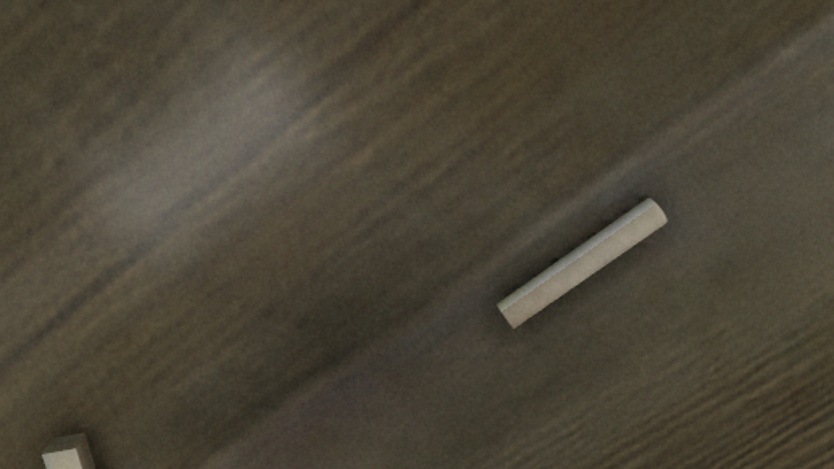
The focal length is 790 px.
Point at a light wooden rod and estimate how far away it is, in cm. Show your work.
Position in the image: (570, 276)
Edge pixels: (504, 317), (660, 208)
Span in pixels = √((660 - 504)² + (317 - 208)²) = 190 px
True span ≈ 4.8 cm
Depth = focal length · true span / span in pixels = 790 · 4.8 / 190 = 20.0 cm
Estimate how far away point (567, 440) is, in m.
0.235
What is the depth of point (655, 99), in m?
0.203
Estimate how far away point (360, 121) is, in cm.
20.4
